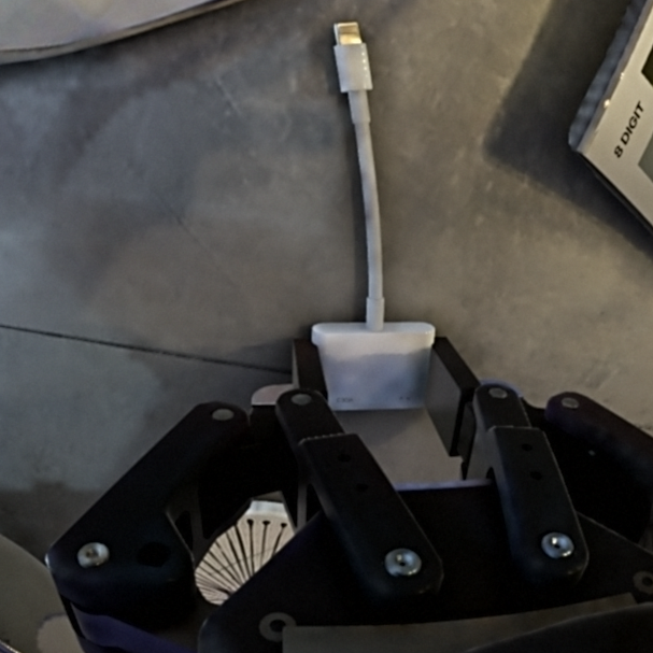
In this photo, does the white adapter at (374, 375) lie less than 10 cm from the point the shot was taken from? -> No
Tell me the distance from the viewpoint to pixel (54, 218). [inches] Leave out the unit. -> 5.7
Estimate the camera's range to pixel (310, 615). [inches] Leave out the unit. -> 2.7
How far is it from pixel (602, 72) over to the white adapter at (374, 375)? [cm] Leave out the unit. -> 11.0
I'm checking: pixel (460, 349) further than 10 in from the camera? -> No
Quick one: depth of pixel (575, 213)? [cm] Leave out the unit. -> 15.9
